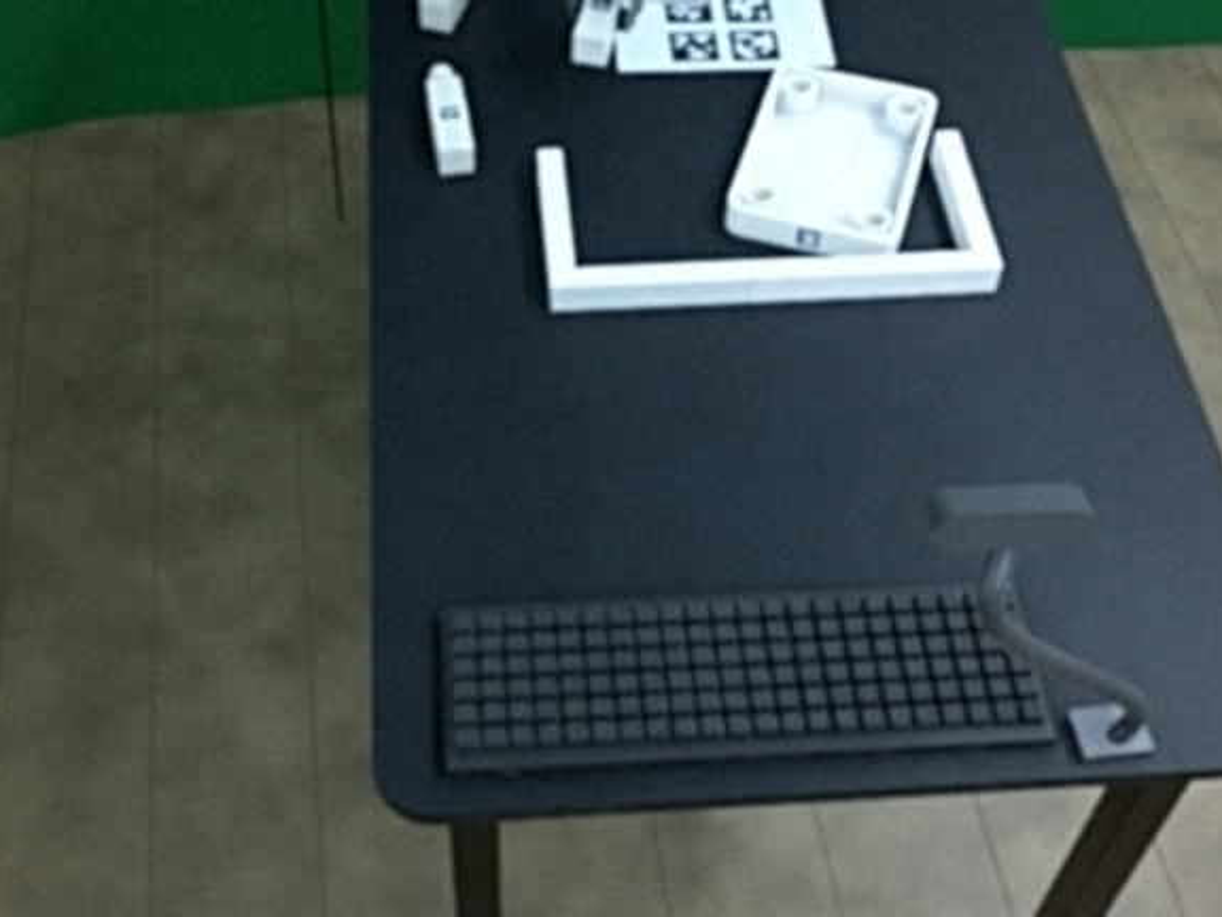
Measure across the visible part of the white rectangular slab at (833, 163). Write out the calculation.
Physical size ≈ 15.2 cm
Edge pixels: (749, 144), (914, 182)
Apparent size = √((914 - 749)² + (182 - 144)²) = 169 px
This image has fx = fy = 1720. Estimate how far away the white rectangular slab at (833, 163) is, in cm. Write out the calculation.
Distance from the camera = focal length × physical size / apparent size = 1720 × 15.2 / 169 = 154.7 cm
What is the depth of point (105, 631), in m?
2.138
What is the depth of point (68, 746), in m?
2.038
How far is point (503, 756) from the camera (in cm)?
119.7
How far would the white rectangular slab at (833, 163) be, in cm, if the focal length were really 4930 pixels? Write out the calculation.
Distance from the camera = focal length × physical size / apparent size = 4930 × 15.2 / 169 = 443.4 cm
